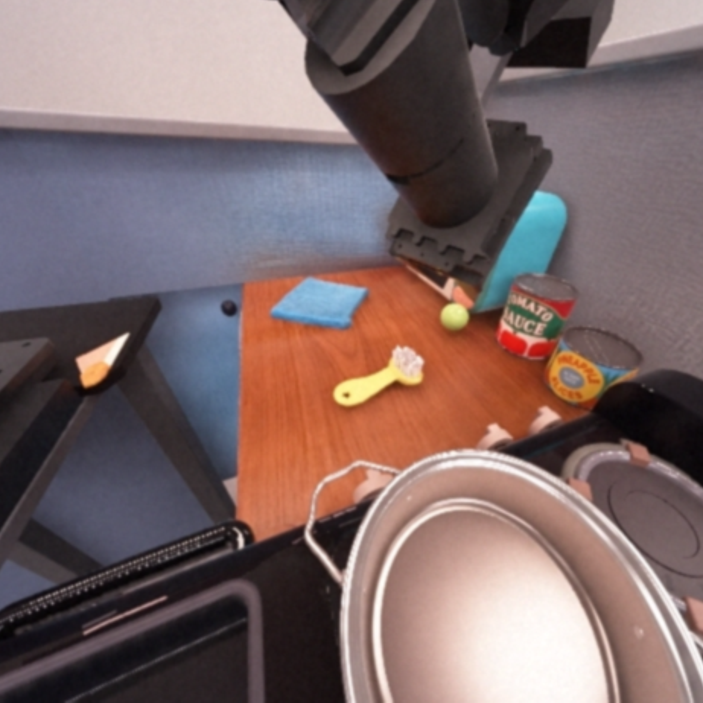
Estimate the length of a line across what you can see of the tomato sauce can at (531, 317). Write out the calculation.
True size ≈ 10.5 cm
Opposite edges: (513, 355), (552, 275)
Apparent size = √((552 − 513)² + (355 − 275)²) = 89 px
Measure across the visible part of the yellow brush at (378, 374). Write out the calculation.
True size ≈ 8.9 cm
Opposite edges: (334, 390), (422, 360)
Apparent size = √((422 − 334)² + (390 − 360)²) = 93 px
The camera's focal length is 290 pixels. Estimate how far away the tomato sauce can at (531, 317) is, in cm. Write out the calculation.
Depth = focal length × true size ÷ apparent size = 290 × 10.5 ÷ 89 = 34.2 cm
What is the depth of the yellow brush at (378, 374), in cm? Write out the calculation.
Depth = focal length × true size ÷ apparent size = 290 × 8.9 ÷ 93 = 27.8 cm
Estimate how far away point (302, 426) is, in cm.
24.3
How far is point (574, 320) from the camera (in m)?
0.369
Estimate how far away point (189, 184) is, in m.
0.365
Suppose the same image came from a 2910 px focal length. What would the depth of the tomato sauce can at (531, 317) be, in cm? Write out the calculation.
Depth = focal length × true size ÷ apparent size = 2910 × 10.5 ÷ 89 = 343.3 cm
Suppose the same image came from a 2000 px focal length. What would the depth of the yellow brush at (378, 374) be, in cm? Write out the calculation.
Depth = focal length × true size ÷ apparent size = 2000 × 8.9 ÷ 93 = 191.4 cm
